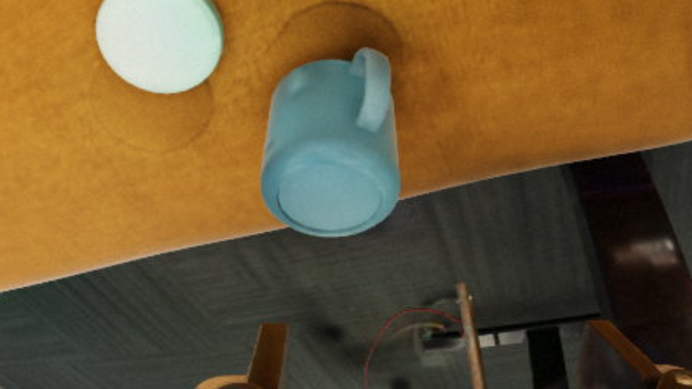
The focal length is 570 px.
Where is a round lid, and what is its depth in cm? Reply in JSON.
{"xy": [150, 37], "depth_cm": 32.8}
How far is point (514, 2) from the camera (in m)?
0.30
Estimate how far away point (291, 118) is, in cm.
31.7
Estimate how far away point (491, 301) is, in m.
1.34
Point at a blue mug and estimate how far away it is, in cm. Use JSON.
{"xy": [332, 119], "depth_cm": 30.7}
